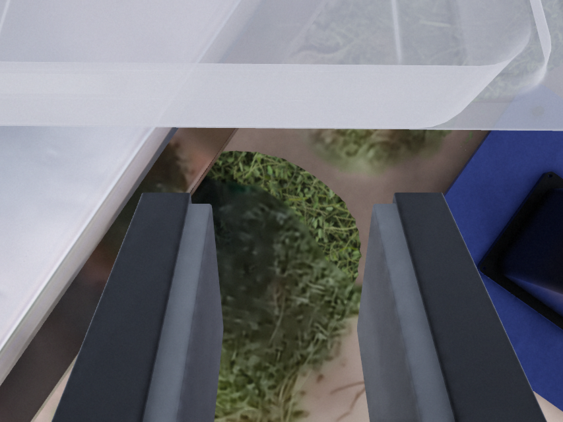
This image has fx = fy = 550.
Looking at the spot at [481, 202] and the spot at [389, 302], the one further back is the spot at [481, 202].
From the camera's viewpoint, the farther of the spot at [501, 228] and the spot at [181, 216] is the spot at [501, 228].
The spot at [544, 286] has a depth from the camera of 74.8 cm.
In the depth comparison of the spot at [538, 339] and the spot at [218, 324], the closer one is the spot at [218, 324].
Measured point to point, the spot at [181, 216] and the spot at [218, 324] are 2.1 cm apart.
